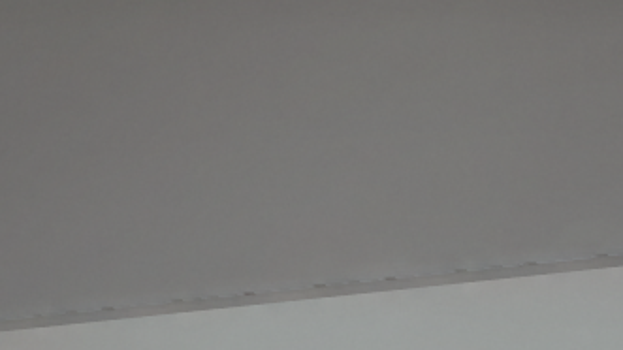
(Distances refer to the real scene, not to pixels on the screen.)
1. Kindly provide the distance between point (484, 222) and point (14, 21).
155 mm
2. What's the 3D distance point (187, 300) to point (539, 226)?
91 mm
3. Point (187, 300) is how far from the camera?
490 mm
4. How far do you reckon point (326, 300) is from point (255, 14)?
91 mm
